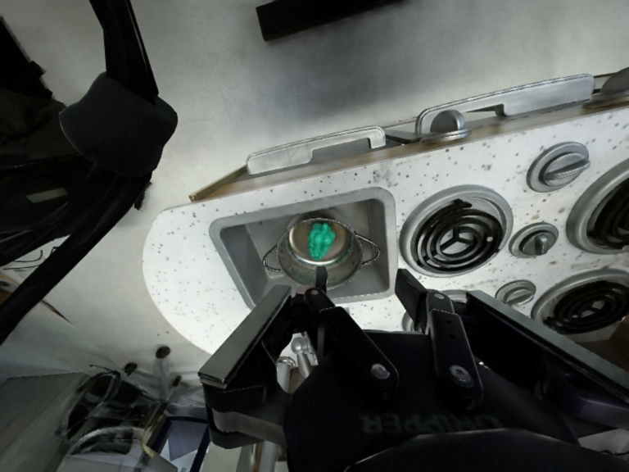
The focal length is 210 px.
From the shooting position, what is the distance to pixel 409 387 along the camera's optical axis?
6.7cm

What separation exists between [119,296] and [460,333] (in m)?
1.64

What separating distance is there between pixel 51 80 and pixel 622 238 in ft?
4.65

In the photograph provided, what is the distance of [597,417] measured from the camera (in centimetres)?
6.3

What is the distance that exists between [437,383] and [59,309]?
202.9cm

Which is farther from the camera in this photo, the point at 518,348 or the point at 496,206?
the point at 496,206

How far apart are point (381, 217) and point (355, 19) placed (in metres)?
0.67

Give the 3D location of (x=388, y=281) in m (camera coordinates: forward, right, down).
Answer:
(0.318, 0.114, 0.070)

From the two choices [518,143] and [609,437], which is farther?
[518,143]

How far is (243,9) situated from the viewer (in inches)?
23.13

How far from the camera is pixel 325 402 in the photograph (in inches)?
2.45

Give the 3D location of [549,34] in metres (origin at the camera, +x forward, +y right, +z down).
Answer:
(0.586, 0.662, -0.570)

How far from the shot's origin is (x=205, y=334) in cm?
40.4

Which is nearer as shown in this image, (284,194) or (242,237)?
(284,194)

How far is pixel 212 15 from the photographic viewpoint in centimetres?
59.6

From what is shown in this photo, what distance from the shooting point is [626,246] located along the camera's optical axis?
0.831 ft

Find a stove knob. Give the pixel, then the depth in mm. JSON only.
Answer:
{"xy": [519, 295], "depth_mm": 308}

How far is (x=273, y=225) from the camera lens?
35.6 centimetres
